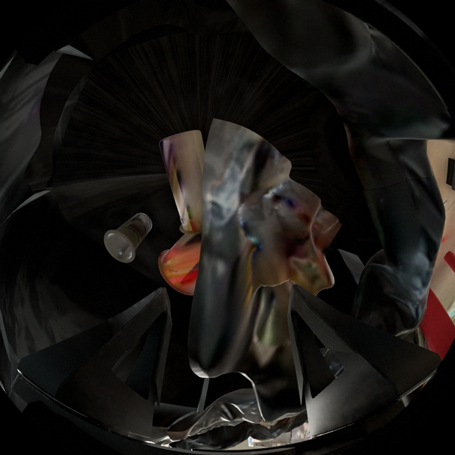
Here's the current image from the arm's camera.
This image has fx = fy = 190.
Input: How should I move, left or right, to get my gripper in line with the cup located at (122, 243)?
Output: left
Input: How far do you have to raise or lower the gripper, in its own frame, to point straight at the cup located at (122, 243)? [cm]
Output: down by 2.0
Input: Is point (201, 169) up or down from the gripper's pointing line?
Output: up
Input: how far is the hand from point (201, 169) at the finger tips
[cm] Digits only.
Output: 10.2
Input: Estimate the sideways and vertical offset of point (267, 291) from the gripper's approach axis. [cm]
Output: right by 3.7 and down by 5.1
